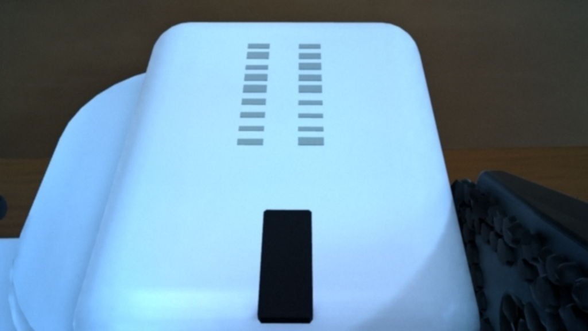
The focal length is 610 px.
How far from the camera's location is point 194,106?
7.5 cm

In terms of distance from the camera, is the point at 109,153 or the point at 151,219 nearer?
the point at 151,219

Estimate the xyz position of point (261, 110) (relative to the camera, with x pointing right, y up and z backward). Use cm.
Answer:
(-0.4, 0.7, -7.5)

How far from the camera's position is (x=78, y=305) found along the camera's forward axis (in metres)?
0.059

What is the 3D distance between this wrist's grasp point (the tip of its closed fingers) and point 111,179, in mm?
18

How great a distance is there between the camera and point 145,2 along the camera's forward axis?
131mm

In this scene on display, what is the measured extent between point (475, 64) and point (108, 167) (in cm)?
9.4

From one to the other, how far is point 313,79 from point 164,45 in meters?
0.023

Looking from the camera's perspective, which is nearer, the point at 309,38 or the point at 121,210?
the point at 121,210

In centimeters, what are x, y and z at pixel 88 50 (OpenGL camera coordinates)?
(-4.7, 2.6, -13.9)

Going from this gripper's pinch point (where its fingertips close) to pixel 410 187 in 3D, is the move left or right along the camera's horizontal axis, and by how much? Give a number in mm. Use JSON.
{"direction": "right", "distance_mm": 21}

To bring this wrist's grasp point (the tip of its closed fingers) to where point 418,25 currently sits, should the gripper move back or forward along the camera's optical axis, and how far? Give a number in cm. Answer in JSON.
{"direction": "forward", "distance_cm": 5.8}

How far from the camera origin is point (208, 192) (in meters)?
0.065

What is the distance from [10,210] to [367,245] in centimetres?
11.9

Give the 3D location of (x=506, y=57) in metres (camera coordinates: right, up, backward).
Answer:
(0.050, 0.025, -0.144)

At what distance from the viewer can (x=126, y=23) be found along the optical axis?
0.440ft

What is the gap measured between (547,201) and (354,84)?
1.16 inches

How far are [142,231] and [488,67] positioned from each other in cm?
10.9

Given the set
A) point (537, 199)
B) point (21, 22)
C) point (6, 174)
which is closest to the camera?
point (537, 199)

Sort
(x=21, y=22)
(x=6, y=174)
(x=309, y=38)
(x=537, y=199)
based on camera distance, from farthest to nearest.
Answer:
(x=6, y=174) > (x=21, y=22) > (x=309, y=38) > (x=537, y=199)

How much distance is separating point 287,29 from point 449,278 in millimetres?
45

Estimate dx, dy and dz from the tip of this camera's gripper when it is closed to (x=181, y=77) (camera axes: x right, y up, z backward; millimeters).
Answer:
(-6, 15, 0)

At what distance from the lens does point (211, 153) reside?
69mm

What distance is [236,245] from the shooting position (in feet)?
0.197

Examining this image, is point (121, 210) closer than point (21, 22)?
Yes

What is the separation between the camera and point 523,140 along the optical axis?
164 mm

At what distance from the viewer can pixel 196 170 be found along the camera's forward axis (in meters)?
0.067
